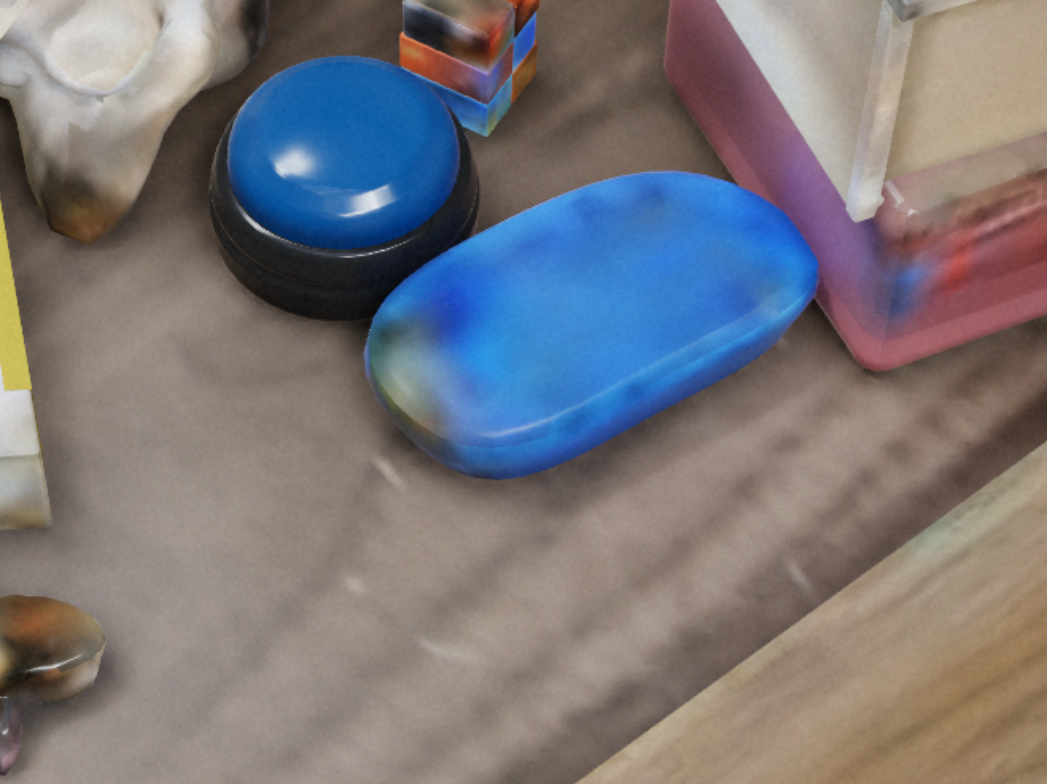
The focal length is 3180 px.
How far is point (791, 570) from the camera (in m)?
0.985
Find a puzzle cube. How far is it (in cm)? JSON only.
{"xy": [470, 42], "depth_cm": 105.3}
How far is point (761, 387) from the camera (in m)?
1.026
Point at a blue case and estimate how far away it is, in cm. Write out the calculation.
Position in the image: (505, 318)
Edges: (389, 419), (779, 210)
Span in the image = √((779 − 389)² + (419 − 210)²) = 442 px
Real span ≈ 14.8 cm
Distance = focal length × real span ÷ span in the image = 3180 × 14.8 ÷ 442 = 106.5 cm
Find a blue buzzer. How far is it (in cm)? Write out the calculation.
Position in the image: (323, 145)
Edges: (230, 271), (442, 99)
Span in the image = √((442 − 230)² + (271 − 99)²) = 273 px
Real span ≈ 8.9 cm
Distance = focal length × real span ÷ span in the image = 3180 × 8.9 ÷ 273 = 103.7 cm
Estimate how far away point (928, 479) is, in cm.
100.6
